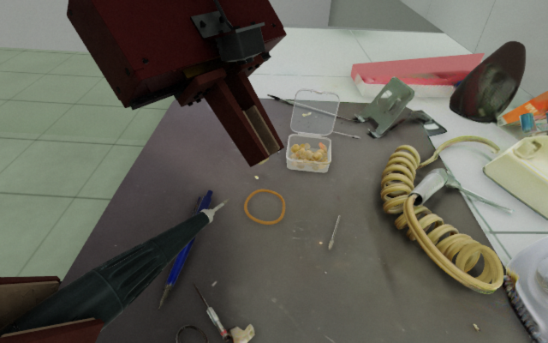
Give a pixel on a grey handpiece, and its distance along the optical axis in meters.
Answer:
(438, 179), 0.372 meters

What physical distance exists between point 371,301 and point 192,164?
0.845 ft

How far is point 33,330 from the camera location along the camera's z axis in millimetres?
131

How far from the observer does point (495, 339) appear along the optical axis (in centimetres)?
26.6

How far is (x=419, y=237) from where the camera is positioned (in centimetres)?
27.2

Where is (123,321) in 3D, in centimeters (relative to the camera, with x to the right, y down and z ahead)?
(-11.6, 11.6, 26.7)

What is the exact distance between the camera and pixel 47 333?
132 mm

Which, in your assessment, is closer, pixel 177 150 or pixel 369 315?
pixel 369 315

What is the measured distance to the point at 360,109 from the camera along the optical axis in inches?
21.92

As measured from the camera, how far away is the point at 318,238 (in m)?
0.339

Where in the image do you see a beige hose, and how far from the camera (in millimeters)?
(416, 229), 279 millimeters

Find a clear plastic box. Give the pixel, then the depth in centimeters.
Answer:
(318, 123), 44.6 centimeters

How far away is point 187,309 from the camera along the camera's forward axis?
0.276 m

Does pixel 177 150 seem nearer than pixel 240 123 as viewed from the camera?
No

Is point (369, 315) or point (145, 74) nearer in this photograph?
point (145, 74)

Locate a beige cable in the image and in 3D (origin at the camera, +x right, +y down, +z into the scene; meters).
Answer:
(481, 139), at (0.280, -0.043, 0.467)

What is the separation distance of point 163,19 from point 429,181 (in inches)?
11.41

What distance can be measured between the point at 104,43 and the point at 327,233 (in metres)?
0.249

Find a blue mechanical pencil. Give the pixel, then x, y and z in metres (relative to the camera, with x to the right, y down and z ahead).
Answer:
[168,288], at (-0.087, 0.096, 0.285)

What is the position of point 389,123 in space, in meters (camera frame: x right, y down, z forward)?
(0.161, -0.066, 0.484)

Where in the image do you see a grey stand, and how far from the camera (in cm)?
(399, 93), 48.5 cm

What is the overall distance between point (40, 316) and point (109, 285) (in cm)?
2.9

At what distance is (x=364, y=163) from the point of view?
0.440 m
